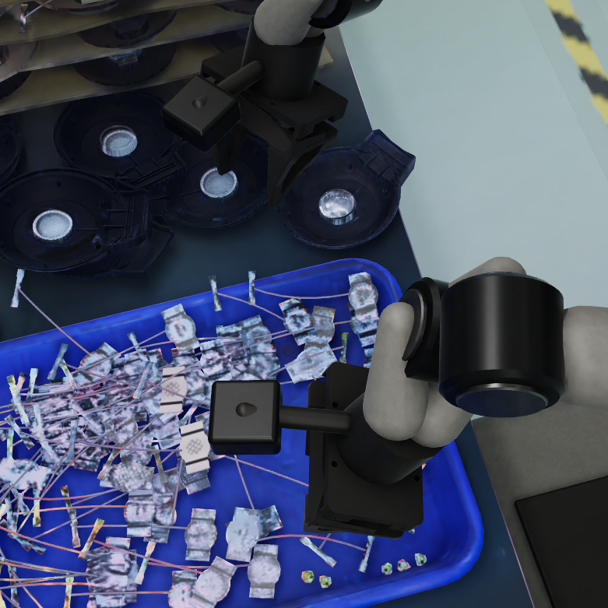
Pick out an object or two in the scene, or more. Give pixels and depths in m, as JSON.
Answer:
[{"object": "small module", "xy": [261, 571], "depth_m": 0.786}]

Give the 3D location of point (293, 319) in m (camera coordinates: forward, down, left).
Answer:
(0.877, 0.013, 0.008)

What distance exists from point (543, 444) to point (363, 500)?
0.812 metres

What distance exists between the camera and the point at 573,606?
4.241 feet

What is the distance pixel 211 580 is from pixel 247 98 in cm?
35.9

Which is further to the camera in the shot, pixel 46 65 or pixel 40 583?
pixel 46 65

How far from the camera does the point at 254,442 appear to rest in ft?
2.052

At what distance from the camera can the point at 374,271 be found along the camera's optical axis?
0.884m

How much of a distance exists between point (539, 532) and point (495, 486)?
84mm

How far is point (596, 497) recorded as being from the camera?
4.465 ft

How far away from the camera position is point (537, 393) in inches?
20.59

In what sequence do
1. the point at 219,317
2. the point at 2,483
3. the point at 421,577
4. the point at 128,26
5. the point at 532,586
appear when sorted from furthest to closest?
the point at 532,586, the point at 128,26, the point at 219,317, the point at 2,483, the point at 421,577

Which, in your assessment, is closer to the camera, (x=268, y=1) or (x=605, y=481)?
(x=268, y=1)

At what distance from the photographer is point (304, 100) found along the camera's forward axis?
0.817m

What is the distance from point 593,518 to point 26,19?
0.900m

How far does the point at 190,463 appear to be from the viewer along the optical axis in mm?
814

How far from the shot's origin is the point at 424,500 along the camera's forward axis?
2.669 ft

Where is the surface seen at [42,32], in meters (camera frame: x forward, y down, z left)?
(0.924, -0.232, 0.224)
